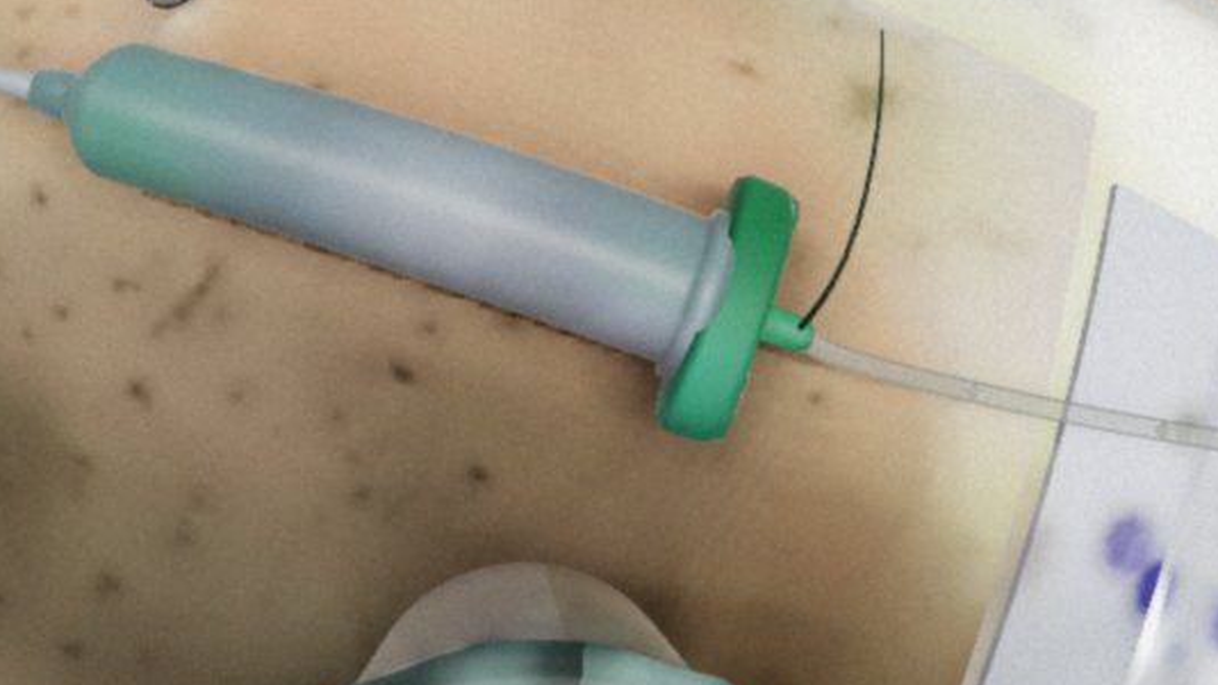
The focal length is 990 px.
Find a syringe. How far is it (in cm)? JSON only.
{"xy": [272, 151], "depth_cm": 15.4}
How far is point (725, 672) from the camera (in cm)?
18.1
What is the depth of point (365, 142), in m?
0.15
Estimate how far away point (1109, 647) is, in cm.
17.8
